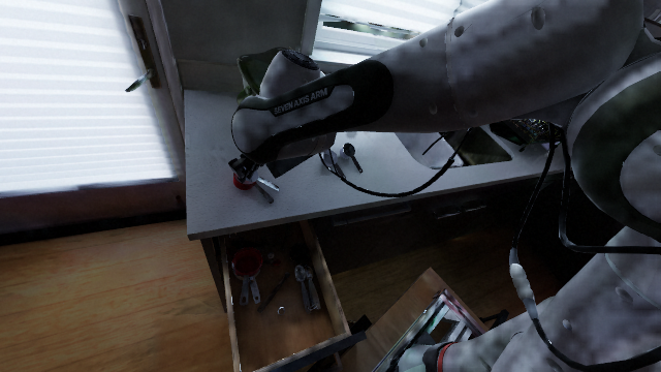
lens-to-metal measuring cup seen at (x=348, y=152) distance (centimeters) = 90
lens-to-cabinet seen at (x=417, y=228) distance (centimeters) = 128
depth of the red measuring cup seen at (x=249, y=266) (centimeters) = 70
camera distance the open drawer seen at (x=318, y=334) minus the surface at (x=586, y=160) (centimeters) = 49
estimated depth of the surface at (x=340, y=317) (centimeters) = 61
